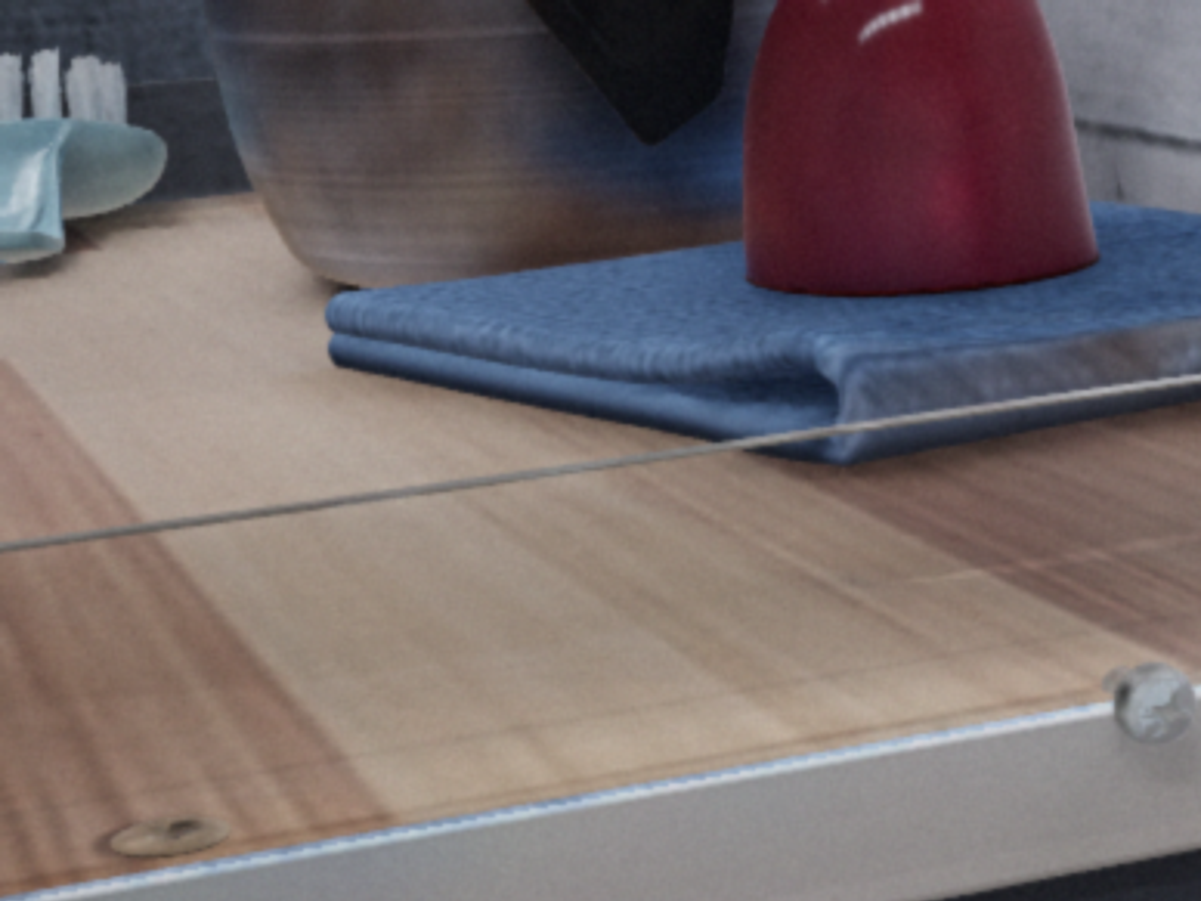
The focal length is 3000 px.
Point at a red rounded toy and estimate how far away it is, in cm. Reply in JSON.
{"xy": [985, 193], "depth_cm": 33.4}
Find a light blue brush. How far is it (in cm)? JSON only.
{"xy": [51, 147], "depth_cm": 51.7}
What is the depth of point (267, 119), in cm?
41.3
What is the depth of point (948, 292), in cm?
33.4
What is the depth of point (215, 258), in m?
0.478
